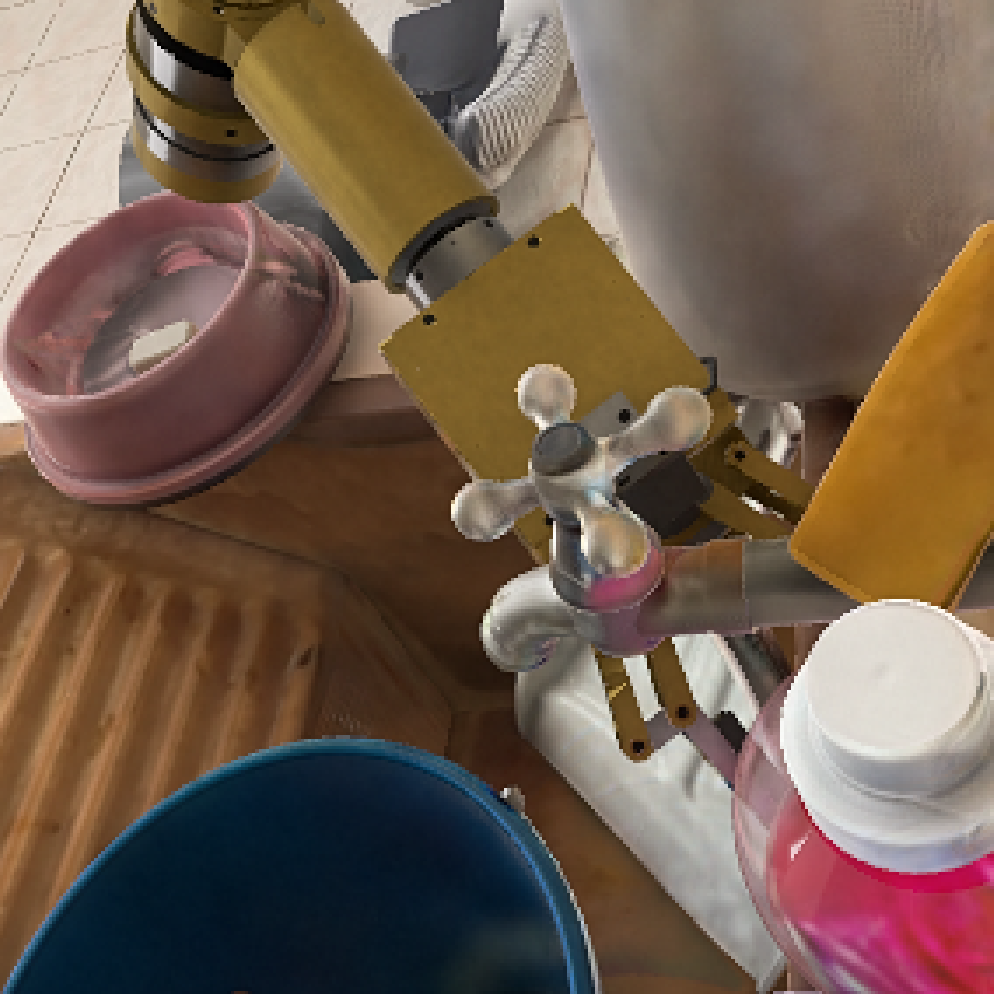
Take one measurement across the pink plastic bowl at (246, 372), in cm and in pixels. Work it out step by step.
Actual size ≈ 20.6 cm
Edge pixels: (24, 442), (325, 242)
Size in the image = sqrt((325 - 24)^2 + (442 - 242)^2) = 361 px
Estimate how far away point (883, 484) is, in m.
0.26
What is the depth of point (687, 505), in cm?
37.6
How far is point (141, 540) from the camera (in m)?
0.74
